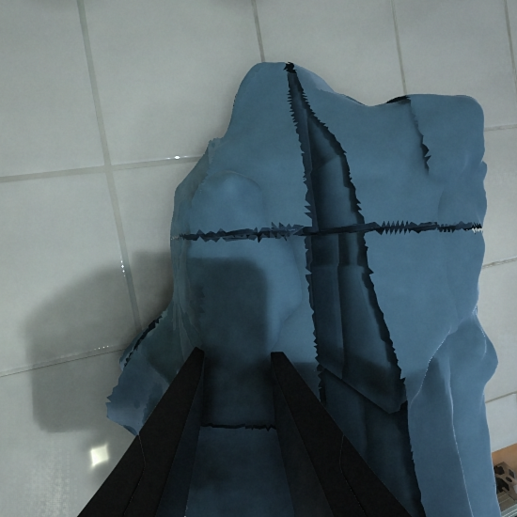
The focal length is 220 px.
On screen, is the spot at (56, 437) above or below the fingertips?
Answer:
below
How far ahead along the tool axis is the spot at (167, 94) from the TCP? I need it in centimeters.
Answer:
about 10.7 centimeters
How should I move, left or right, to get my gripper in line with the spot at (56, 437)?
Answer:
left
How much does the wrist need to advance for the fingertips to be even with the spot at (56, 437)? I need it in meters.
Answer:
about 0.010 meters
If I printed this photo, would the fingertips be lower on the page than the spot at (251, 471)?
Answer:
no
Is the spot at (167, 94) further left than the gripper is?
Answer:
yes
